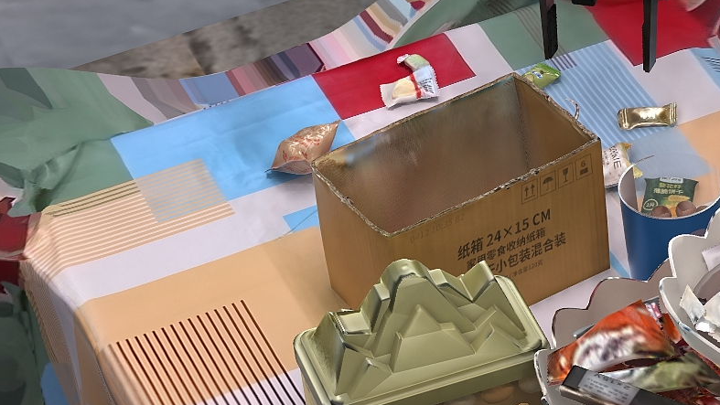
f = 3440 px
Looking through the camera, the olive green mountain-shaped lid at pixel (344, 369) is about ten feet away.
The distance between the lens and the orange white packet at pixel (607, 340) is ten feet.
The Euclidean distance from the olive green mountain-shaped lid at pixel (344, 369) to the surface at (623, 204) measures one foot.
From where the picture was taken, the surface at (620, 334) is about ten feet away.
In camera coordinates, the surface at (547, 375) has a depth of ten feet.
